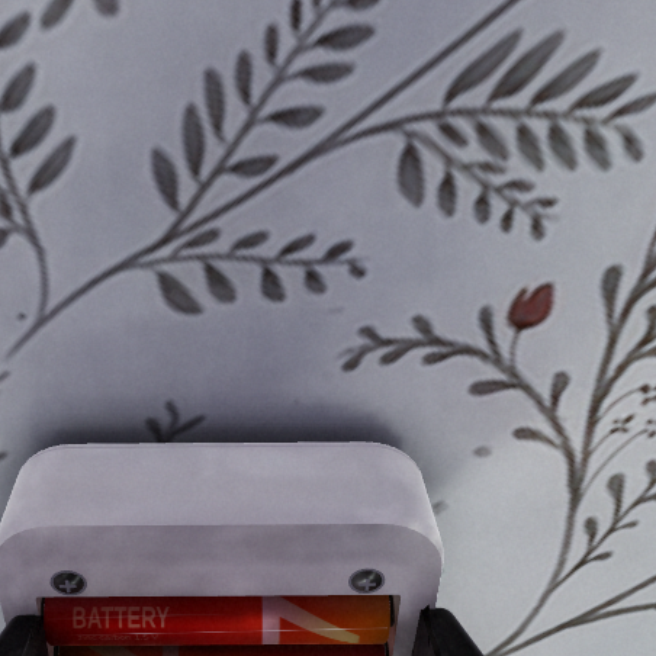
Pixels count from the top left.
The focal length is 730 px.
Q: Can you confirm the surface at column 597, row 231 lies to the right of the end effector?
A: Yes.
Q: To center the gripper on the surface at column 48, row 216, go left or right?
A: I'm going with left.
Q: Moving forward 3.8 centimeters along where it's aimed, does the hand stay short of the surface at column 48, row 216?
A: No.
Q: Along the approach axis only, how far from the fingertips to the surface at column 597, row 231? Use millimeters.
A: Estimated 18 millimeters.
